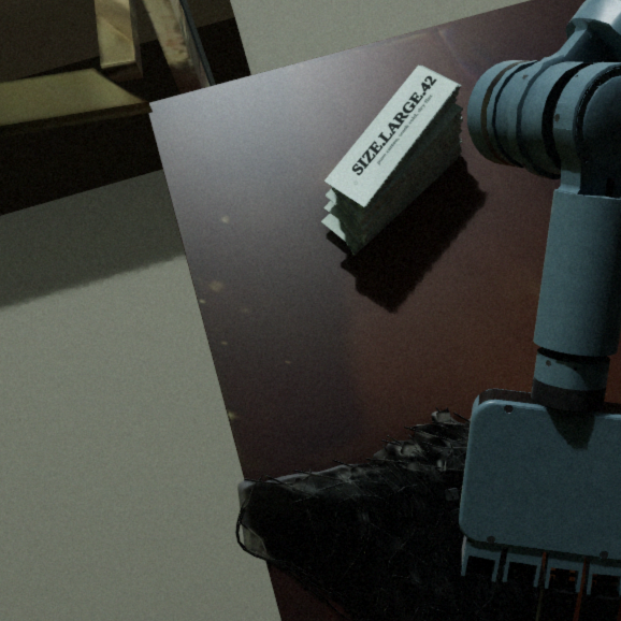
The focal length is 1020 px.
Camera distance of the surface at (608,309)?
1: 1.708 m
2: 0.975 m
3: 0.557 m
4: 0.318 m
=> 3: 0.557 m
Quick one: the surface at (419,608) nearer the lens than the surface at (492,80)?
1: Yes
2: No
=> 2: No
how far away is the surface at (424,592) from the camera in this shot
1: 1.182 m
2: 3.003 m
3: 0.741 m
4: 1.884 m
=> 3: 0.741 m
